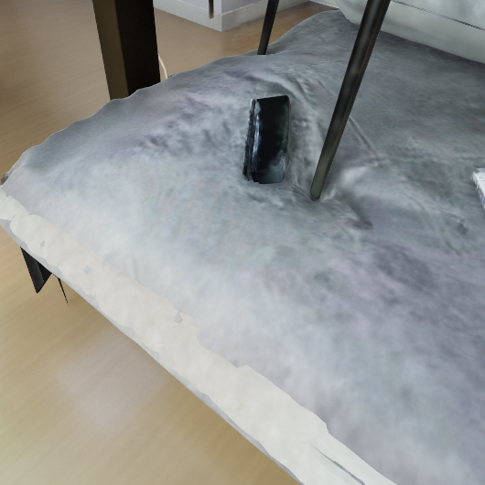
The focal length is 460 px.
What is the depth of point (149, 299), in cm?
52.1
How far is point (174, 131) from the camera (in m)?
0.688
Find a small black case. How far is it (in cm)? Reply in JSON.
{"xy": [272, 128], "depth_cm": 64.9}
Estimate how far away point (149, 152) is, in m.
0.640
